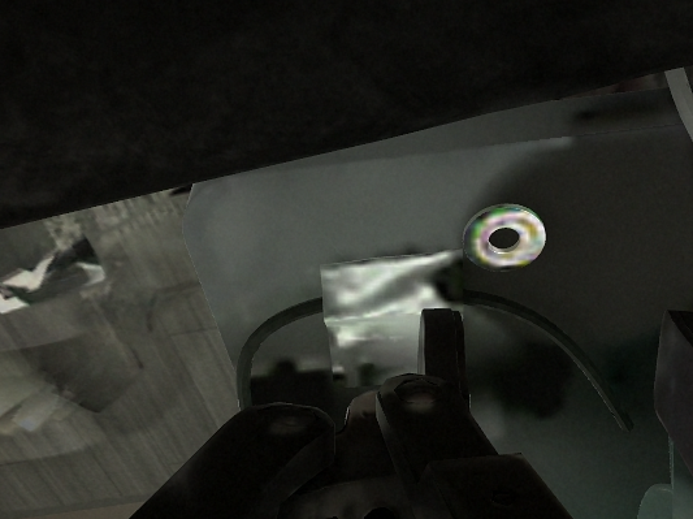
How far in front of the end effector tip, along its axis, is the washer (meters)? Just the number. 0.072
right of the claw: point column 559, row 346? Yep.
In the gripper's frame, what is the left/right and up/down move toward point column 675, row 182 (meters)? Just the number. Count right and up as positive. [+0.043, +0.023]
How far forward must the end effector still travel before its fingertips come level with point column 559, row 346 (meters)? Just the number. 0.090
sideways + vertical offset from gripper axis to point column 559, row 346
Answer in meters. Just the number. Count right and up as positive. [+0.019, -0.034]
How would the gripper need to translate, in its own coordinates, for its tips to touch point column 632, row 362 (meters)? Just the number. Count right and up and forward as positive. [+0.043, -0.041, +0.093]
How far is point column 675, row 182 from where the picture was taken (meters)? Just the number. 0.228
